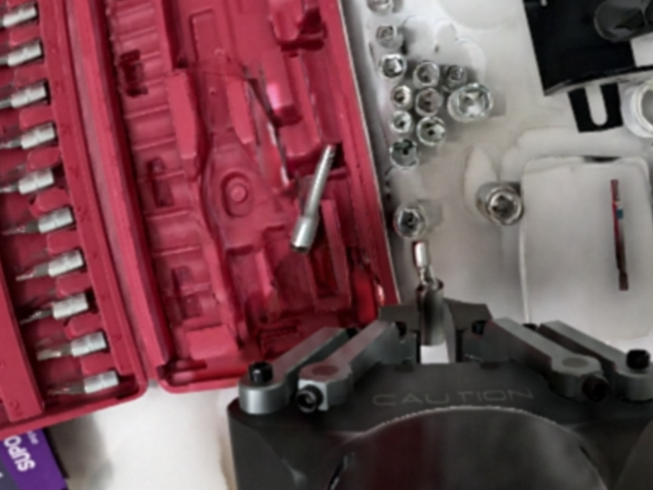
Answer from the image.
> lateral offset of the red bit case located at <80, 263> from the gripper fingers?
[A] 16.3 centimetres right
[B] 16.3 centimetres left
[B]
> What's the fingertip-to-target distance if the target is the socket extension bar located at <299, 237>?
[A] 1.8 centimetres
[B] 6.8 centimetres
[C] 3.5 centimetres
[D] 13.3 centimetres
[B]
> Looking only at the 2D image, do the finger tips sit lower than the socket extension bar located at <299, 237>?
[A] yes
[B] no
[A]
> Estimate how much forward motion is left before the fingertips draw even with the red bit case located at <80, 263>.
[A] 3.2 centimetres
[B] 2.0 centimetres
[A]
